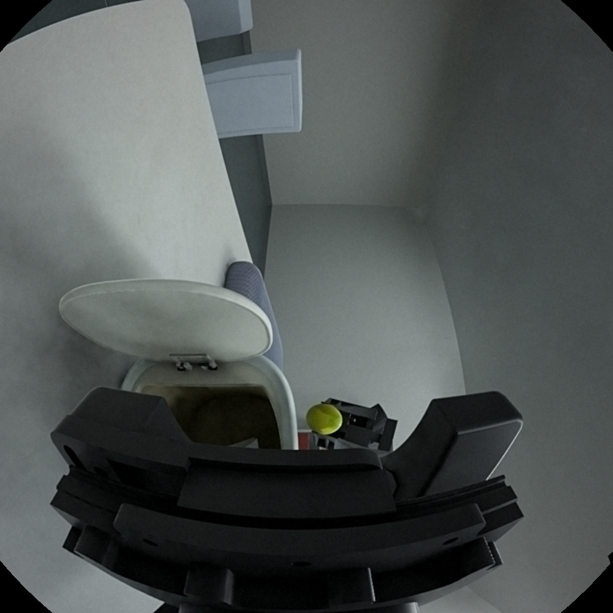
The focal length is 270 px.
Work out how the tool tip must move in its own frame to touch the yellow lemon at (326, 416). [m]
It's 0.045 m right, 0.199 m down and 0.225 m forward.
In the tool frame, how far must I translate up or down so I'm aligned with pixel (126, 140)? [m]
In the gripper's frame, the vertical correction needed to align with pixel (126, 140) is 0.191 m up.
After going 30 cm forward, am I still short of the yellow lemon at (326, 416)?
No
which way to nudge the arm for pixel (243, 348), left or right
It's left for pixel (243, 348).
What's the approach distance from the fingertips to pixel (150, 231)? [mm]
Roughly 117 mm ahead of the tips.
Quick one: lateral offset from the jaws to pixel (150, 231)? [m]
From here, 0.129 m left.
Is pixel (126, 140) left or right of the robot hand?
I'm going with left.
